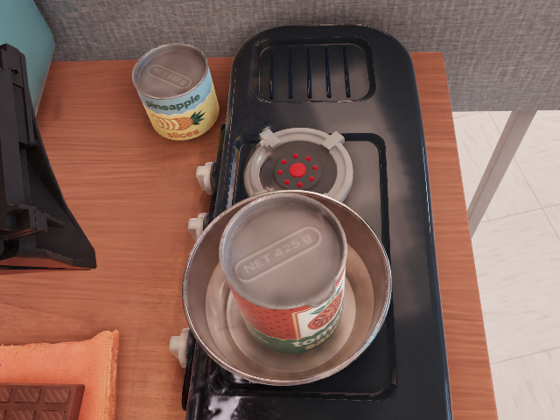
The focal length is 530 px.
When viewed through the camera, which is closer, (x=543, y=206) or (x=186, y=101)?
(x=186, y=101)

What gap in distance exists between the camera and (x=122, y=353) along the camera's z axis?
1.256ft

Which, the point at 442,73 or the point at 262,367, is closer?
the point at 262,367

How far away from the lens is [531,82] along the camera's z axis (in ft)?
1.81

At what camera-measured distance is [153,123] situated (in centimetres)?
47.5

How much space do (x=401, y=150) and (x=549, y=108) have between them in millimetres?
287

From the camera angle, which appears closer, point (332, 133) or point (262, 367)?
point (262, 367)

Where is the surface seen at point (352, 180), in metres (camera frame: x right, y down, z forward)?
(0.053, -0.022, 0.389)

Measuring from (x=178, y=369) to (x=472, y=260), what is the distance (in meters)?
0.23

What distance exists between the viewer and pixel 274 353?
0.32m

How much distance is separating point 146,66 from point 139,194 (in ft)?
0.37

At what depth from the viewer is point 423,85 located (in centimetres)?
49.0

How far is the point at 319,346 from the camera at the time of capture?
324 mm

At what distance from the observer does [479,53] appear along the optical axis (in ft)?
1.71

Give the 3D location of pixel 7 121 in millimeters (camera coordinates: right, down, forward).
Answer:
(-121, -39, 233)

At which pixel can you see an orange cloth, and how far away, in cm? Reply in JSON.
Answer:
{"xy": [16, 360], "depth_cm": 37.7}

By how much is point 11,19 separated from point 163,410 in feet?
1.13

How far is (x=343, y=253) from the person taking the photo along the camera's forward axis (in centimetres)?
26.4
